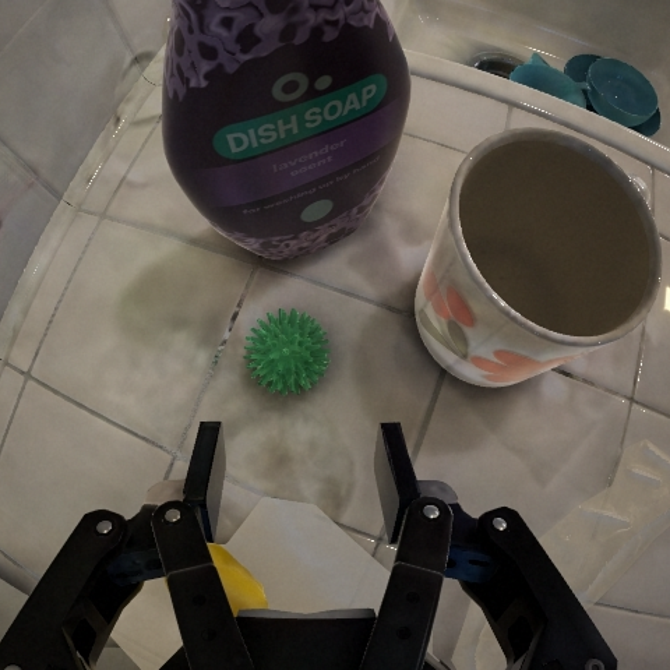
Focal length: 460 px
To aim the arm at the purple soap bottle located at (320, 95), jog it 0.007 meters right and 0.112 meters up.
The gap from the gripper tips to the green spiky ball is around 0.052 meters.
For pointing at point (69, 53), the required shift in the wrist image is up.
The remaining forward travel before the fingers are even with point (69, 53) is 0.147 meters.
For the fingers to line up with point (69, 53), the hand should shift 0.134 meters left.
The vertical component of point (307, 289)'s offset from the gripper axis, in the wrist image, is 0.014 meters up.
